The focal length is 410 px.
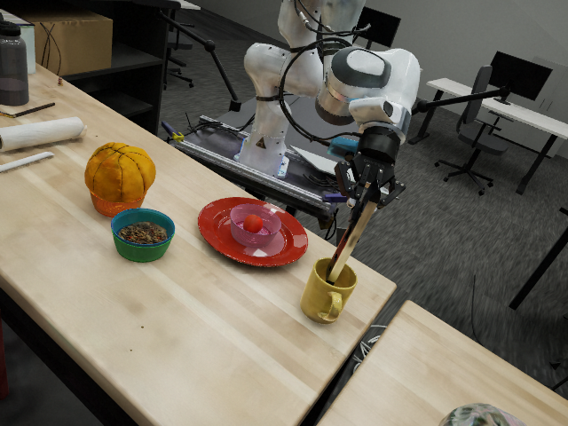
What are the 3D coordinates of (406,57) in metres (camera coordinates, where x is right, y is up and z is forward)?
(0.232, 0.294, 0.782)

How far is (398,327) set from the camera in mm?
846

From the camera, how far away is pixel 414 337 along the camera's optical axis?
0.83 m

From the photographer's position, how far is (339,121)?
2.835 ft

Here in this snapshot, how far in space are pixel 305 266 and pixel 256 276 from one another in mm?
128

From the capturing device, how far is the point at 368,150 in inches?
28.86

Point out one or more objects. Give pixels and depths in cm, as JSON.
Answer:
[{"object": "plush pumpkin", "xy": [120, 178], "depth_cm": 81.9}, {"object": "blue bowl", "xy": [133, 214], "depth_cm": 84.5}, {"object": "white paper roll", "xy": [17, 132], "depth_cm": 97.2}, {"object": "green bowl", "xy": [157, 250], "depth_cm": 78.8}, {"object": "pink bowl", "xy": [263, 213], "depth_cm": 99.0}, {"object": "yellow cup", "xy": [327, 304], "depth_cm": 76.0}]

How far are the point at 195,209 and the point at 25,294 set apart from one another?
1.344 ft

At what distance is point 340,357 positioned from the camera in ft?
2.42

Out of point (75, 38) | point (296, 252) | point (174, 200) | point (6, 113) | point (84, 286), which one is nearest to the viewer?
point (84, 286)

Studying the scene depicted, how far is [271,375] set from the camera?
2.189ft

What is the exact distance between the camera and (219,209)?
993 mm

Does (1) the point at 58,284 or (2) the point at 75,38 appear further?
(2) the point at 75,38

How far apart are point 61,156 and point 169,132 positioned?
15.45 inches

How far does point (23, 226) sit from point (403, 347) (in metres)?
0.77

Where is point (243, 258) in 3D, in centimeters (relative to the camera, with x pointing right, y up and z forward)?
(-8.4, -9.5, 85.7)

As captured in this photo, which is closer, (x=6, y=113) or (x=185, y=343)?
(x=185, y=343)

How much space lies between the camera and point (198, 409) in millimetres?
588
